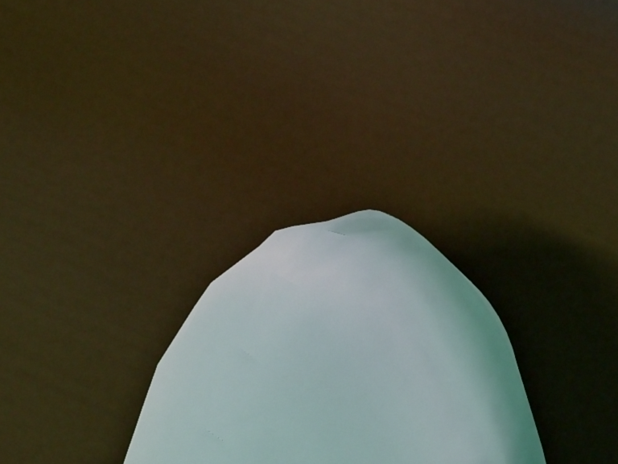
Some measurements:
### Note to self: check how much farther the point at column 82, row 101 is from the camera than the point at column 382, row 251. Roughly is fine.
2 in.

### I need the actual distance from the point at column 590, row 421 to the point at column 82, row 101, not the on-screen one. Roughly is fine.
4 in.

### Tell me the distance from the viewpoint to the point at column 590, row 421. Roughly is fine.
5 in.

### I want the one farther from the camera, the point at column 584, row 450 or the point at column 419, row 439.
The point at column 584, row 450.

